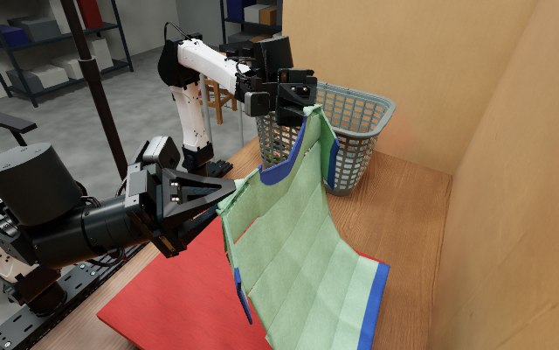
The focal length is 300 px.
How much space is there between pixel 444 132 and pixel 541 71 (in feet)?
1.755

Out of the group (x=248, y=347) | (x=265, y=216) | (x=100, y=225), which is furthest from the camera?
(x=248, y=347)

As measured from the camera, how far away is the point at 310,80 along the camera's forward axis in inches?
21.14

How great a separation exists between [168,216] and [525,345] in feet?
1.243

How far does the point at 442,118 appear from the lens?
1.064 m

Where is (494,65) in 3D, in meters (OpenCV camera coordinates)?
(0.644, -0.328, 0.909)

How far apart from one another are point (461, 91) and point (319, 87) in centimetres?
46.9

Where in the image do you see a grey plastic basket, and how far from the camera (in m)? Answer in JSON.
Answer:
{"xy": [345, 157], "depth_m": 0.906}

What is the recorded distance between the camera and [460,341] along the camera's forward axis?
1.576ft

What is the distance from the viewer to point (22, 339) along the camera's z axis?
23.94 inches

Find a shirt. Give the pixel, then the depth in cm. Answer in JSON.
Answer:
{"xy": [321, 271], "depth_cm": 59.3}

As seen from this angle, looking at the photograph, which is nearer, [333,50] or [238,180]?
[238,180]

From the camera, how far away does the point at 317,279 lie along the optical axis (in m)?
0.577

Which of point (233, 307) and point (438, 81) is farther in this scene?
point (438, 81)

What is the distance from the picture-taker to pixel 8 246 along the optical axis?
1.053 ft

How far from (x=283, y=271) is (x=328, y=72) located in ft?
3.053

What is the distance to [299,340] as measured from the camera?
508 millimetres

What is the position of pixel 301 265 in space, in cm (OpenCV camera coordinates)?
(3.9, 15.7, 52.8)

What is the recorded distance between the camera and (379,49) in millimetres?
1055
